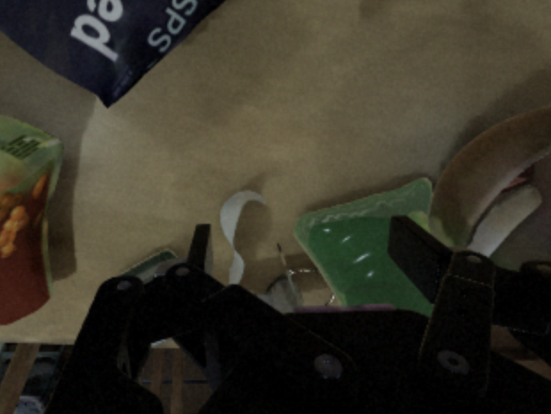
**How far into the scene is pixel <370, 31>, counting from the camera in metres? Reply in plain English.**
0.350 metres, roughly.

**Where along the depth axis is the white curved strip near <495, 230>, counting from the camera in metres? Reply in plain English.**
Estimated at 0.514 metres.

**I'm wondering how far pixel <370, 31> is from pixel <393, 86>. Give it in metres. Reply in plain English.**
0.074 metres

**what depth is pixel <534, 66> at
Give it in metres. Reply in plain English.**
About 0.419 metres.

